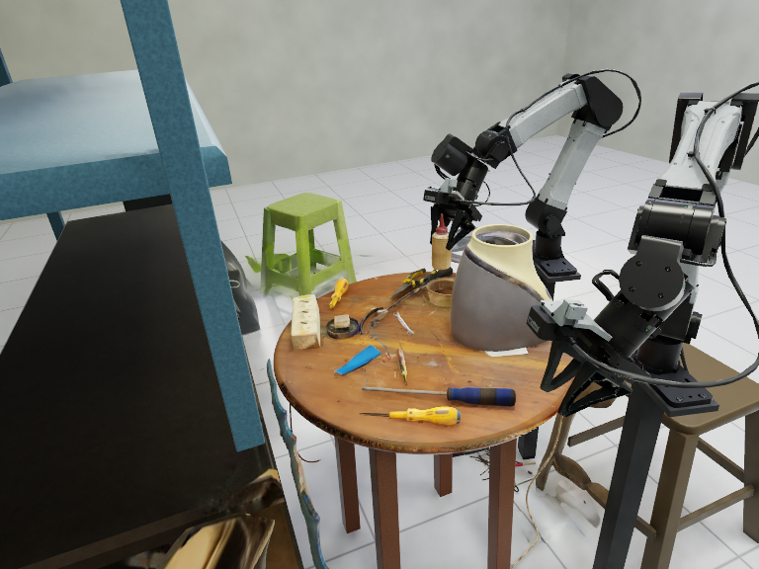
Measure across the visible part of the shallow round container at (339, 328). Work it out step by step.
Physical size ≈ 6.7 cm
Edges: (326, 330), (358, 327)
Size in the image = √((358 - 326)² + (330 - 327)²) = 32 px
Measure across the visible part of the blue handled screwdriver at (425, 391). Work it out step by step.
Physical size ≈ 25.6 cm
Edges: (361, 387), (515, 398)
Size in the image = √((515 - 361)² + (398 - 387)²) = 154 px
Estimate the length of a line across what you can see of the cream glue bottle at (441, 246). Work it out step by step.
Physical size ≈ 9.0 cm
Edges: (441, 230), (441, 270)
Size in the image = 270 - 230 = 40 px
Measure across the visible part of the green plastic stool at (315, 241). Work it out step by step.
Physical size ≈ 43.2 cm
Edges: (261, 252), (347, 236)
Size in the image = √((347 - 261)² + (252 - 236)²) = 87 px
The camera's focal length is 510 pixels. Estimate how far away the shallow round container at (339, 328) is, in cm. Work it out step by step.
Depth = focal length · physical size / size in the image = 510 · 6.7 / 32 = 106.8 cm
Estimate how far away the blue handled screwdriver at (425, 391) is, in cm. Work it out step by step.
Depth = focal length · physical size / size in the image = 510 · 25.6 / 154 = 84.8 cm
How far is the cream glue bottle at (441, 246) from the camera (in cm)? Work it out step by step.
Depth = focal length · physical size / size in the image = 510 · 9.0 / 40 = 114.8 cm
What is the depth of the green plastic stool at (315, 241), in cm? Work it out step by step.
Depth = focal length · physical size / size in the image = 510 · 43.2 / 87 = 253.2 cm
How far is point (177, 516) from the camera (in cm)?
62.8
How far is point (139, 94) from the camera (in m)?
0.91
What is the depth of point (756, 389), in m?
1.14
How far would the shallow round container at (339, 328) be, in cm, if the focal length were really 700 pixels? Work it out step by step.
Depth = focal length · physical size / size in the image = 700 · 6.7 / 32 = 146.6 cm
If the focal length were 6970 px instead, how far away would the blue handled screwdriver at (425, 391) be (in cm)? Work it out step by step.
Depth = focal length · physical size / size in the image = 6970 · 25.6 / 154 = 1158.6 cm
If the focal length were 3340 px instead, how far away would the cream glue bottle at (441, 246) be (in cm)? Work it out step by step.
Depth = focal length · physical size / size in the image = 3340 · 9.0 / 40 = 751.5 cm
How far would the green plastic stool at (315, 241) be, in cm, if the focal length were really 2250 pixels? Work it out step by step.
Depth = focal length · physical size / size in the image = 2250 · 43.2 / 87 = 1117.2 cm
